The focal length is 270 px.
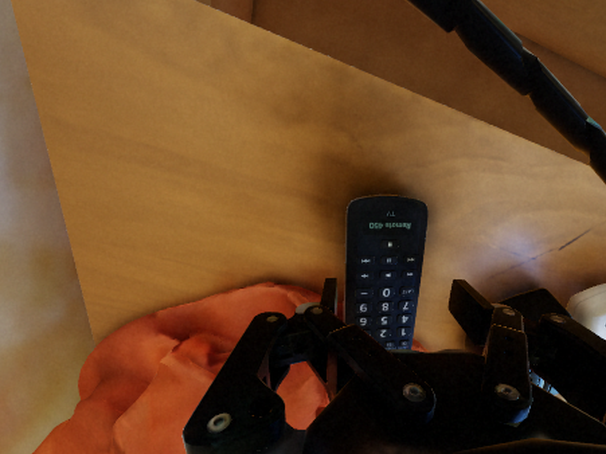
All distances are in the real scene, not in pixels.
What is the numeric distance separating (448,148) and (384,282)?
88mm

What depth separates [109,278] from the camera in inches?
8.65

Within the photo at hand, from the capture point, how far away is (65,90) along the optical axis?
0.17 m

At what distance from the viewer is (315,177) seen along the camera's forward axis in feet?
0.55

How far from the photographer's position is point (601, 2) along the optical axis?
186 mm

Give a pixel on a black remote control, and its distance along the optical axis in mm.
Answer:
(391, 316), 163 mm

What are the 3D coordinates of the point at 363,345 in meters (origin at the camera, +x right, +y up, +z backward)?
(0.022, -0.041, -0.080)

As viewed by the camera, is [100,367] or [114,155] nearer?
[114,155]

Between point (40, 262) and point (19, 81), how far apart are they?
0.470 ft

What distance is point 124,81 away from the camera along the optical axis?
0.540ft

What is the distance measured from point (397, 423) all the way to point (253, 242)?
14.8 cm

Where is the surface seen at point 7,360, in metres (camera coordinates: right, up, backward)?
(-0.243, -0.123, -0.271)

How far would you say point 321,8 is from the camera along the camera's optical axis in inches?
12.60

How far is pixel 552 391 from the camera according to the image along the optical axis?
6.42 inches

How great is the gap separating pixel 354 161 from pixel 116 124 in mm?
128

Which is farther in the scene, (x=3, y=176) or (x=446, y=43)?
(x=446, y=43)

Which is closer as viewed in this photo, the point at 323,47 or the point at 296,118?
the point at 296,118

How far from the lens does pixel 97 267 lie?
21.7 centimetres
